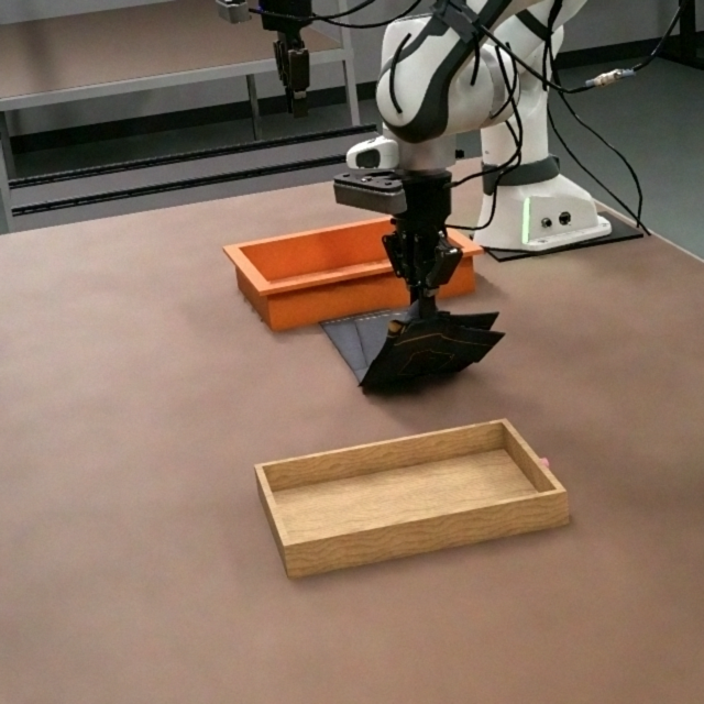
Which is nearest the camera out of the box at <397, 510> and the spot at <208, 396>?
the box at <397, 510>
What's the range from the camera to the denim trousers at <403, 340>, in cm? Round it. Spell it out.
one hundred eighty-eight centimetres
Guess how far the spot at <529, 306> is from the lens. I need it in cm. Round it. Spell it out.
two hundred twenty-seven centimetres
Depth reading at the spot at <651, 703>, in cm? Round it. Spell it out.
one hundred twenty-seven centimetres
